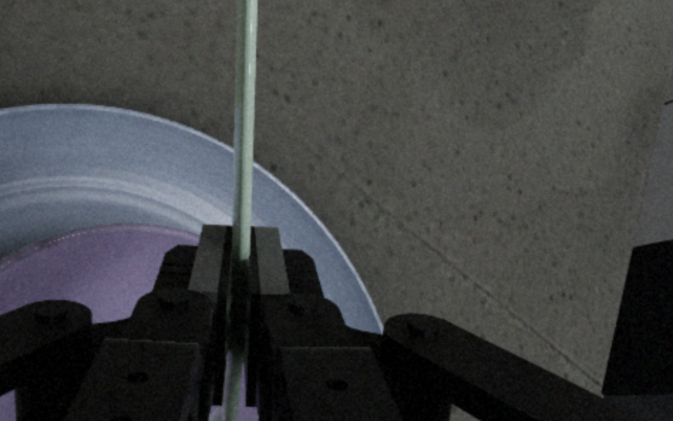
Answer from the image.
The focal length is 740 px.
camera depth of the light green spoon at column 244, row 160:
13 cm
lens-to-spot at pixel column 98, row 366 distance:
9 cm
Distance (the spot at pixel column 564, row 76, the light green spoon at column 244, row 160):
36 cm
spatial distance the spot at pixel column 98, row 337 to the spot at pixel column 569, row 0:
43 cm
distance from camera to the spot at pixel column 564, row 76:
45 cm
